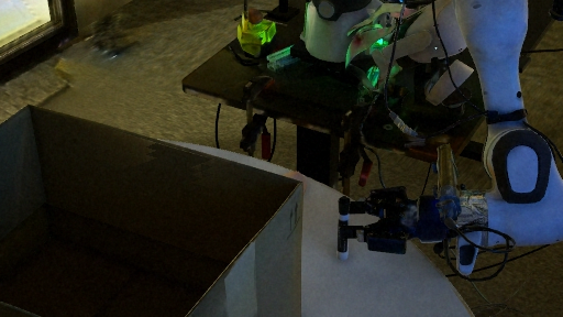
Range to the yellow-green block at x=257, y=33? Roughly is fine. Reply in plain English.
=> Estimated at 2.0 m.
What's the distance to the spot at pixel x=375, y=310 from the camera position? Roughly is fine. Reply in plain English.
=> Looks like 1.4 m.
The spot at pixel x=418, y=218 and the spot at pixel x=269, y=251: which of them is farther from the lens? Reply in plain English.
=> It's the spot at pixel x=418, y=218.
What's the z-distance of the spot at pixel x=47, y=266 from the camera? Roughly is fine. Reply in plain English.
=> It's roughly 1.5 m from the lens.
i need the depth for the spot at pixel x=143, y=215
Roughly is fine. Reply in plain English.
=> Depth: 1.4 m.
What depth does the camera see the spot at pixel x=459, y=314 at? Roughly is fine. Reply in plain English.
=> It's roughly 1.4 m from the lens.
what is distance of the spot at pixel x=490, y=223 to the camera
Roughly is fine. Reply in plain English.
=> 1.4 m from the camera.
